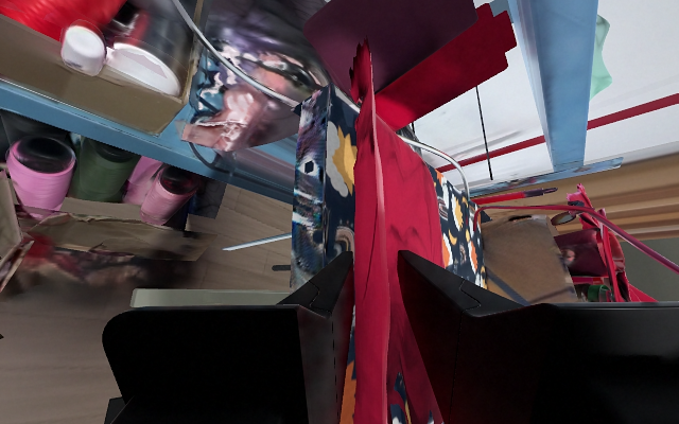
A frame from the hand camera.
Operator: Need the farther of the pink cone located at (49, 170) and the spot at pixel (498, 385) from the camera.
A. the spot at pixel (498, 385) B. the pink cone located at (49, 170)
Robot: B
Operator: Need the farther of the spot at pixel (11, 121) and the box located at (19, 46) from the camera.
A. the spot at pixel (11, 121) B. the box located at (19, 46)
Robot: A
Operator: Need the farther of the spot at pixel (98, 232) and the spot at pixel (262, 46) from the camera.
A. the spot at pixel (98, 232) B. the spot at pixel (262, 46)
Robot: A
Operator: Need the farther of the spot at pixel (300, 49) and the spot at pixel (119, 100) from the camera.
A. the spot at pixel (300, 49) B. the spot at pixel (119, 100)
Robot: A
